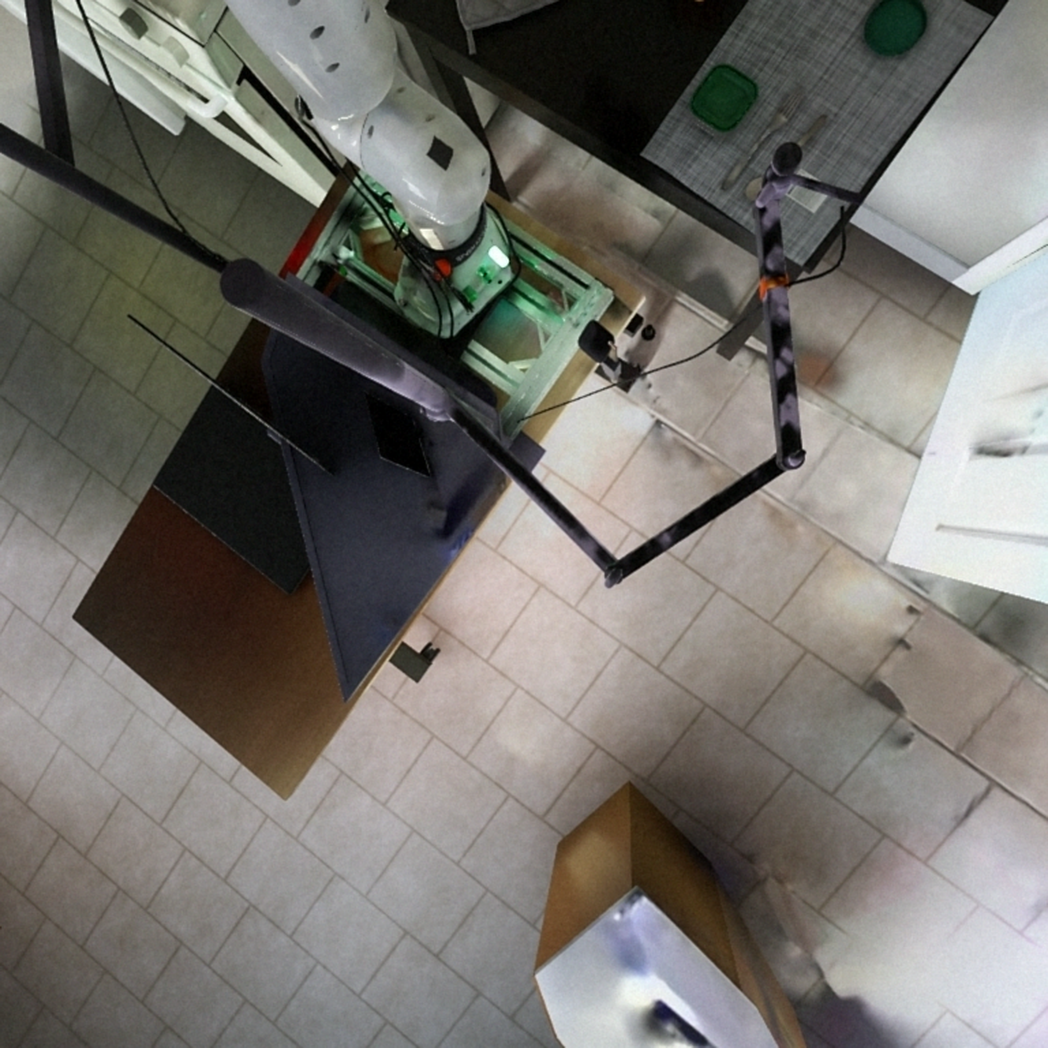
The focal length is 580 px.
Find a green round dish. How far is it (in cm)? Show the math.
Pixel: (901, 26)
Edges: (864, 27), (926, 27)
Span in the image = 926 − 864 = 62 px
Physical span ≈ 9.3 cm
Distance = focal length × physical span / span in the image = 580 × 9.3 / 62 = 87.0 cm
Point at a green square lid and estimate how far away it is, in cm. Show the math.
Pixel: (719, 88)
Edges: (700, 82), (747, 113)
Span in the image = √((747 − 700)² + (113 − 82)²) = 56 px
Physical span ≈ 9.1 cm
Distance = focal length × physical span / span in the image = 580 × 9.1 / 56 = 94.2 cm
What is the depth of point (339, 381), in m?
0.96
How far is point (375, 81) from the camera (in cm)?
53.9
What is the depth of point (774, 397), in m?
0.58
